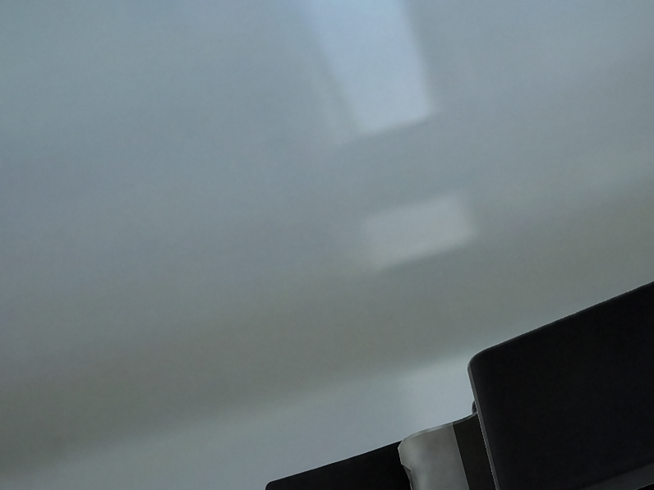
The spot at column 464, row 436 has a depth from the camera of 46.2 centimeters.
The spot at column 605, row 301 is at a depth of 44.0 centimeters.
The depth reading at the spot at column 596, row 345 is 43.9 centimeters.
